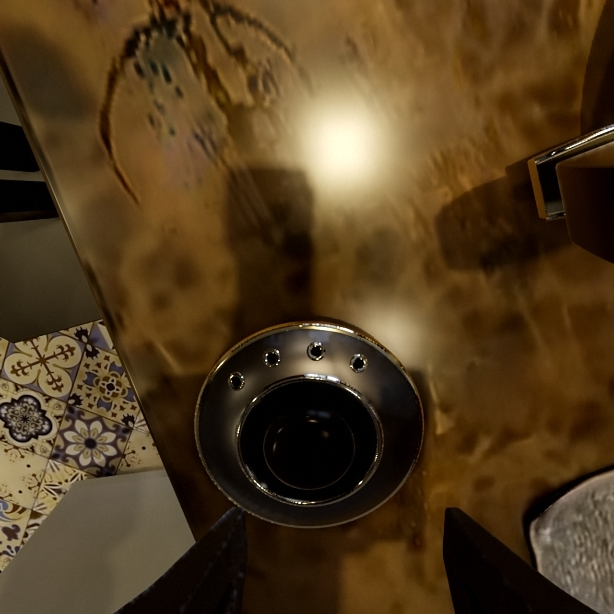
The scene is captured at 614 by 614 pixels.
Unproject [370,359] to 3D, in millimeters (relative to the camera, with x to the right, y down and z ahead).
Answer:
(20, 17, 136)

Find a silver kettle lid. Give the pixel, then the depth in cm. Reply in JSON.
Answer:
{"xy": [342, 399], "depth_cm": 14.5}

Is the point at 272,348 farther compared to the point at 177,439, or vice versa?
the point at 177,439

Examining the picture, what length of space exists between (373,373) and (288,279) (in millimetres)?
43

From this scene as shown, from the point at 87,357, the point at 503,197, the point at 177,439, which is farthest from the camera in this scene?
the point at 87,357

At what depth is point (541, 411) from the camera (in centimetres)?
16.0

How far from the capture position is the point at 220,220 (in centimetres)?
14.2

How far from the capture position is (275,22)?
0.13 metres

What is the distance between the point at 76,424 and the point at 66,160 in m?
1.34

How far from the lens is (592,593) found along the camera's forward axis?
0.18 m

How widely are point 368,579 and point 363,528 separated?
0.03 metres

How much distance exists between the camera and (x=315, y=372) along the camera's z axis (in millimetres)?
133

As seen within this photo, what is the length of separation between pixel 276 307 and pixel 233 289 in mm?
16

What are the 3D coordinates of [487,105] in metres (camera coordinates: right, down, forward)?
(0.057, -0.063, 0.133)

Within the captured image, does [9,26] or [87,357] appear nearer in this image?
[9,26]

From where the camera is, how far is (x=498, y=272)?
0.15m

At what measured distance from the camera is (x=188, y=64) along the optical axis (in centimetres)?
13.0

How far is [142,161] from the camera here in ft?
0.45
